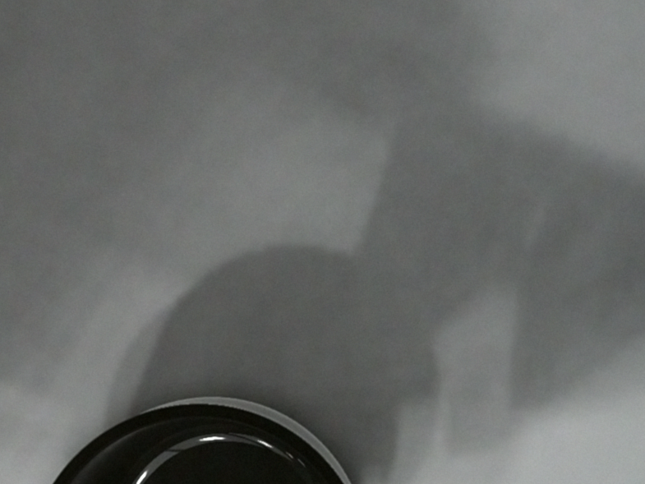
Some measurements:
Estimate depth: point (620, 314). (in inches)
6.3in
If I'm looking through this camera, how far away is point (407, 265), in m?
0.161m
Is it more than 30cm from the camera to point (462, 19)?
No
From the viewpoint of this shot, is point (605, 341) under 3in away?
No
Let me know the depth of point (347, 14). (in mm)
163mm
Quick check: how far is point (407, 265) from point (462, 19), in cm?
4.5cm
